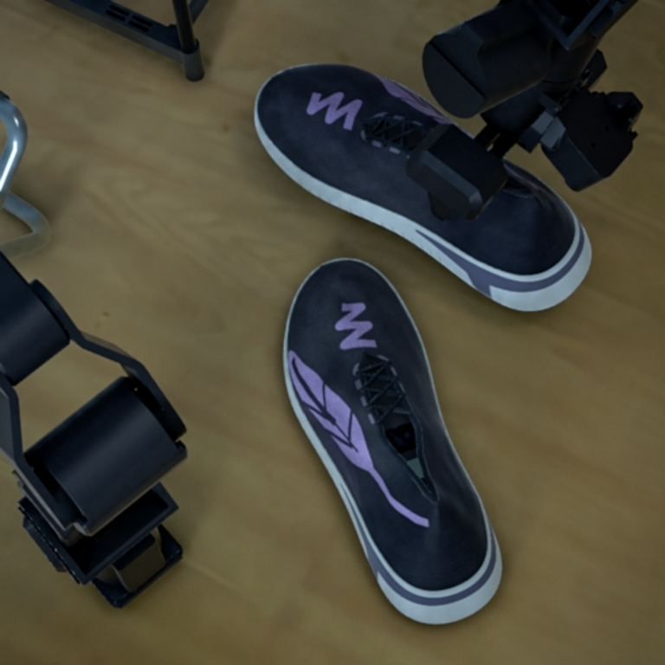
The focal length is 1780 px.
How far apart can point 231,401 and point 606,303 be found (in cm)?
29.7

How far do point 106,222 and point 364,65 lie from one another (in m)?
0.249

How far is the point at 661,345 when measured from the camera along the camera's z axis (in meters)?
1.355

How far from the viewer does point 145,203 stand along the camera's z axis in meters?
1.423

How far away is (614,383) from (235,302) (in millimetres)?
297

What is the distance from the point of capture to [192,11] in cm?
144.9

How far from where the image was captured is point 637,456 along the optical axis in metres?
1.320

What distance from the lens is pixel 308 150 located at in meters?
1.349

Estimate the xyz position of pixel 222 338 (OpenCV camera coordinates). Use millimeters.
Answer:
(-85, 5, 1372)

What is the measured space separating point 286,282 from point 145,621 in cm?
28.6

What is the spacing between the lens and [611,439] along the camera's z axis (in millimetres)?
1326

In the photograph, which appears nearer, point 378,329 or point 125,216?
point 378,329

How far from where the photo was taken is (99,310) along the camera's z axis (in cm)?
138.7

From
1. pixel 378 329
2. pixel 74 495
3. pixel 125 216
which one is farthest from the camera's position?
pixel 125 216

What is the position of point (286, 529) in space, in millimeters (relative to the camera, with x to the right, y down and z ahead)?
(-34, 145, 1309)

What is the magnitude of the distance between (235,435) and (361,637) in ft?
0.594

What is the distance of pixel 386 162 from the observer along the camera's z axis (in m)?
1.315

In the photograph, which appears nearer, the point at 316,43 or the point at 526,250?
the point at 526,250

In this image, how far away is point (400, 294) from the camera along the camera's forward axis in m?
1.381

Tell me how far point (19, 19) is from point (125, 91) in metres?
0.118

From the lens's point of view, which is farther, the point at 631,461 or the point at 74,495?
the point at 631,461

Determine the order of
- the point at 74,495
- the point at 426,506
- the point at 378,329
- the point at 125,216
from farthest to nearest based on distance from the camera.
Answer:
the point at 125,216 → the point at 378,329 → the point at 426,506 → the point at 74,495

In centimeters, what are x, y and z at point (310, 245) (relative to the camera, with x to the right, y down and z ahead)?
(-1.7, -6.8, 140.1)
